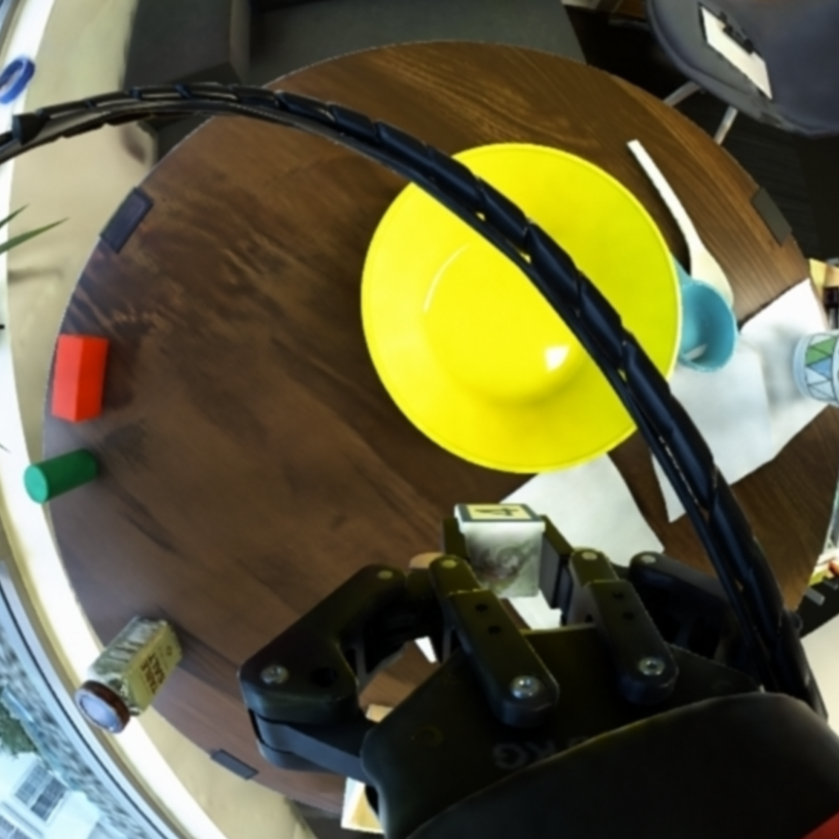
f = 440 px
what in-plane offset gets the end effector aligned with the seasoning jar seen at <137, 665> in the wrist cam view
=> left by 237 millimeters / down by 143 millimeters
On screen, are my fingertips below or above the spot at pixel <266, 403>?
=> below
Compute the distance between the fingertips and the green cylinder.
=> 291 millimeters
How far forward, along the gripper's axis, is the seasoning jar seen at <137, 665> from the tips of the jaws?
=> 55 millimeters
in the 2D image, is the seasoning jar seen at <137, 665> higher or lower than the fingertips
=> lower
